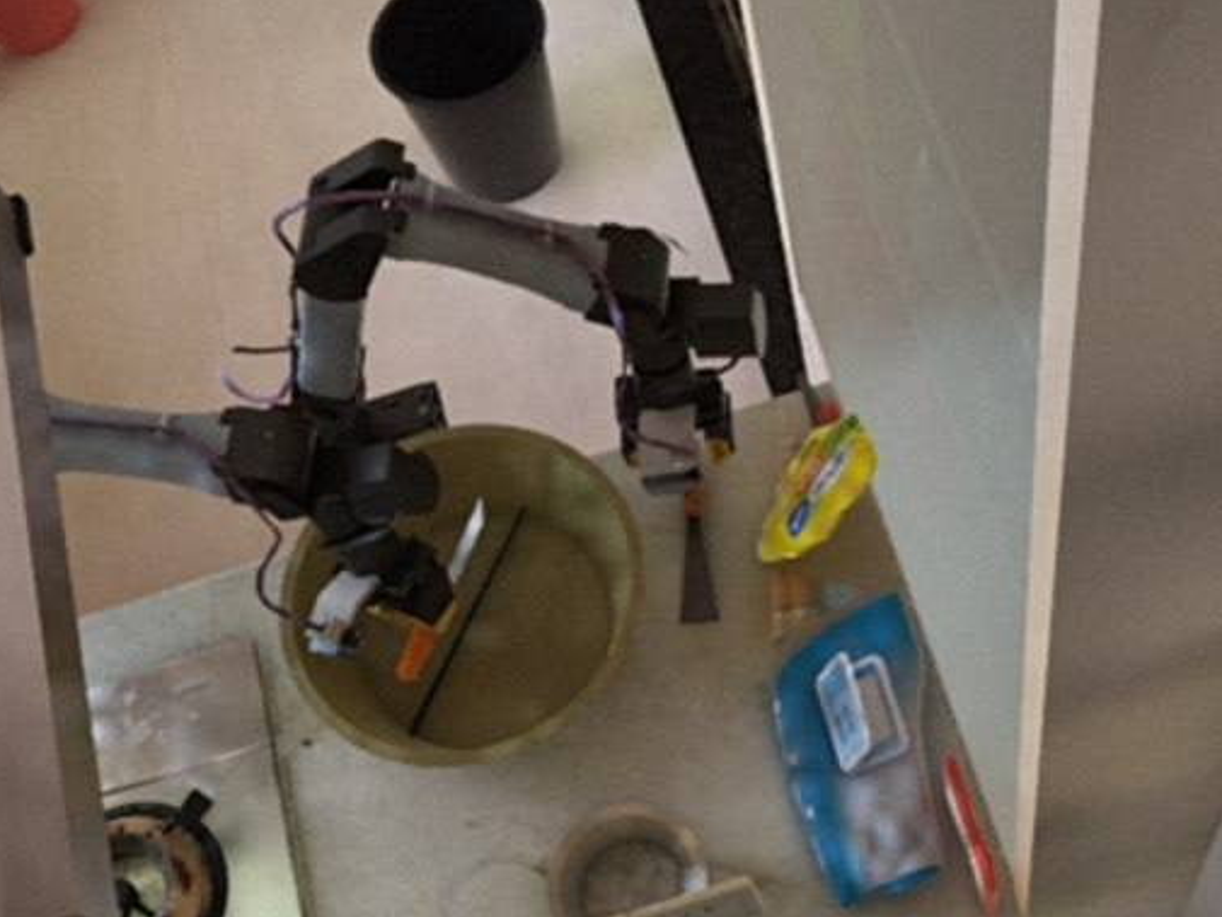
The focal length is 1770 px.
Measured side to side, is the blue wipes bag seen at (855, 785) larger than 0.06 meters? Answer yes or no.
Answer: Yes
For the black bin seen at (485, 136) and the utensil seen at (695, 562), which is farther from the camera?
Answer: The black bin
How far away does the slim red stick seen at (976, 845) sit from the point where this was shot in m?
Answer: 1.51 meters
Give me the range from the camera to the blue wipes bag seen at (855, 785). (in m)
Answer: 1.60 meters
Please compute the straight-line distance between the blue wipes bag seen at (855, 785) and the utensil seen at (695, 562). (in m)
Answer: 0.29 meters
